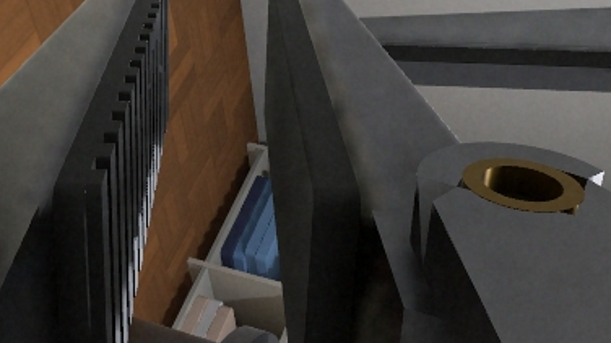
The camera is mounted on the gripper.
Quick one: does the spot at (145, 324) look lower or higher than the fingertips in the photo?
Lower.

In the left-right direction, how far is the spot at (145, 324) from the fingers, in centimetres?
Left: 4.9 centimeters.

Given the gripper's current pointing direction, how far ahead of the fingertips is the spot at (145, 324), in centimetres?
Roughly 29.5 centimeters.

